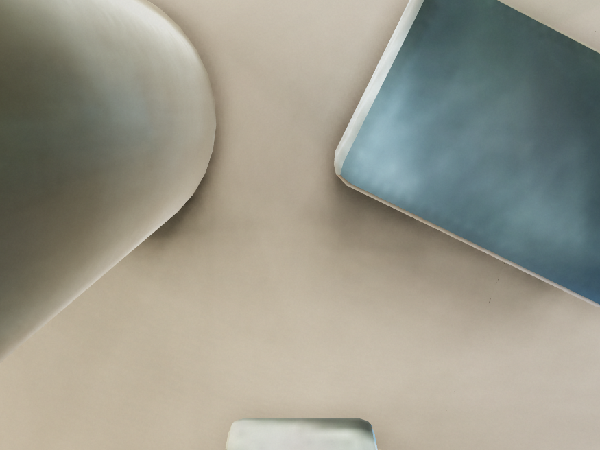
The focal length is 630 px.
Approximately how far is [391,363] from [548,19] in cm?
11.0

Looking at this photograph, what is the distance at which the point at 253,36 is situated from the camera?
17.9 cm

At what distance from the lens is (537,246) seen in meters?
0.156

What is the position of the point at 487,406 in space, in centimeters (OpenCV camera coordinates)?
(6.0, 5.8, 20.0)

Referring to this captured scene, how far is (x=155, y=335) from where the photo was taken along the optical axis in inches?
7.82

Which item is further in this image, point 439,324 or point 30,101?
point 439,324

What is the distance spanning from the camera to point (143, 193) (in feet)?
0.366

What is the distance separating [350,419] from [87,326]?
0.087 m

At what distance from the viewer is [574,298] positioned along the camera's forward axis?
19.2cm

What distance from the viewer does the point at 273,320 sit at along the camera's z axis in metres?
0.197

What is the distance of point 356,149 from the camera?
0.502 feet

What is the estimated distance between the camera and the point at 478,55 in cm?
14.7

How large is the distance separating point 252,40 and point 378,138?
53 mm

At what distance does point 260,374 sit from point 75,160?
13.7cm

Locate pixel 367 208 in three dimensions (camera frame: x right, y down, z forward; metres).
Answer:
(0.020, -0.005, 0.188)

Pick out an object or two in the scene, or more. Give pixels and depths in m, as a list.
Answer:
- dark blue-grey block [518,140]: 0.151 m

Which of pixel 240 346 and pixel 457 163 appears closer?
pixel 457 163
